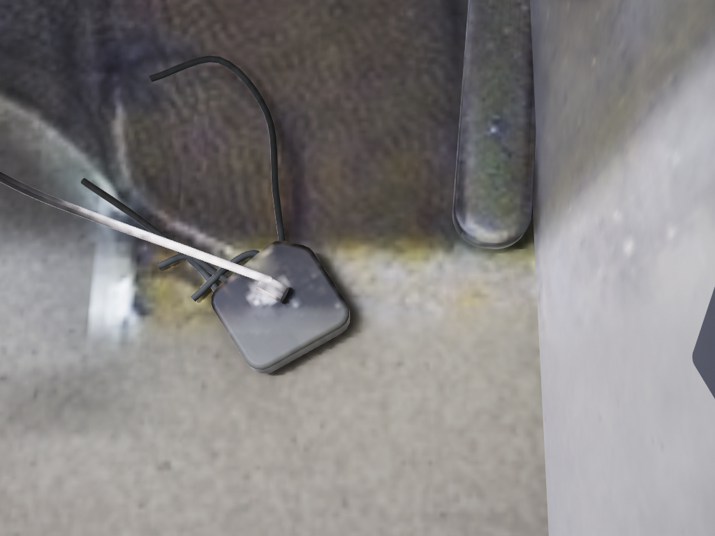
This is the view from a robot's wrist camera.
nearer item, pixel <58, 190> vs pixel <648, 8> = Pixel <648, 8>
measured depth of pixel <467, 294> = 74.9cm
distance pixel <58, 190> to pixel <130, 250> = 9.7cm
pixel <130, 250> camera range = 76.4cm
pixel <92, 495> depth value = 70.4cm
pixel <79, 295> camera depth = 75.2cm
